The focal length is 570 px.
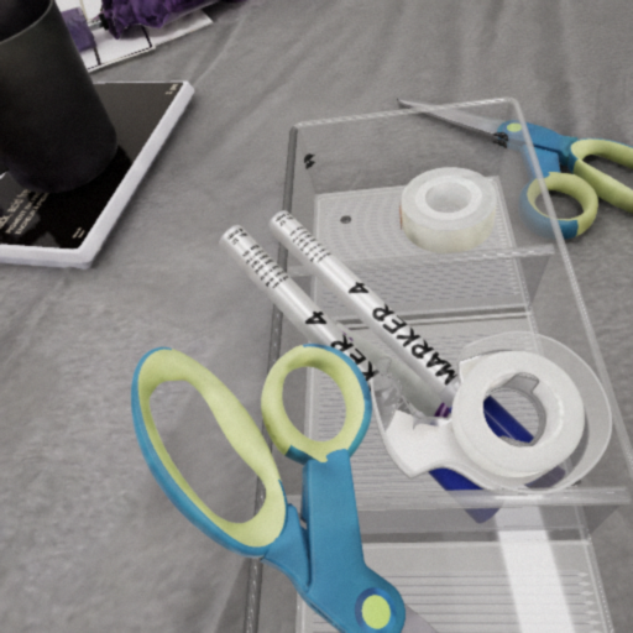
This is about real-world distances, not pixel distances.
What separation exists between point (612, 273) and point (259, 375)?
195mm

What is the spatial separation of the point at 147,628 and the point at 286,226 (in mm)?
180

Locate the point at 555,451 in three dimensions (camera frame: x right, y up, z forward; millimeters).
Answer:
(82, -47, 197)

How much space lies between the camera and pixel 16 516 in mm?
275

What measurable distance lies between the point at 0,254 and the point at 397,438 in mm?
298

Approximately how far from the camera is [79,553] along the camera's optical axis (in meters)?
0.259

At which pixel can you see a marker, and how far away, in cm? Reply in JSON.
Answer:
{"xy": [265, 265], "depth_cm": 24.6}

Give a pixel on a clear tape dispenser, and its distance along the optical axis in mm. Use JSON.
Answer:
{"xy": [490, 365], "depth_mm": 209}

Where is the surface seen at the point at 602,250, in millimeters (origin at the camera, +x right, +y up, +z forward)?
(157, 36, 314)

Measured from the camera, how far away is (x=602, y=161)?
35.6cm

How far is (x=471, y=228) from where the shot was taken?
31.1 cm

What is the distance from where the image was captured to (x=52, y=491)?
280 millimetres

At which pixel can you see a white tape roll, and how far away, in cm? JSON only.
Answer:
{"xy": [416, 219], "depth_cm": 31.9}

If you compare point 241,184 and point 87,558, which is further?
point 241,184

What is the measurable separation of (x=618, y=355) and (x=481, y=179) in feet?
0.402

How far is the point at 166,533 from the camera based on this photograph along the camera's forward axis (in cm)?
25.7

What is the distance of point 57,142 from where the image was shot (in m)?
0.360

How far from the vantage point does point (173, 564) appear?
0.248m

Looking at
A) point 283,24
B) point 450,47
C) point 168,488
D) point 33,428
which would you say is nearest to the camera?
point 168,488
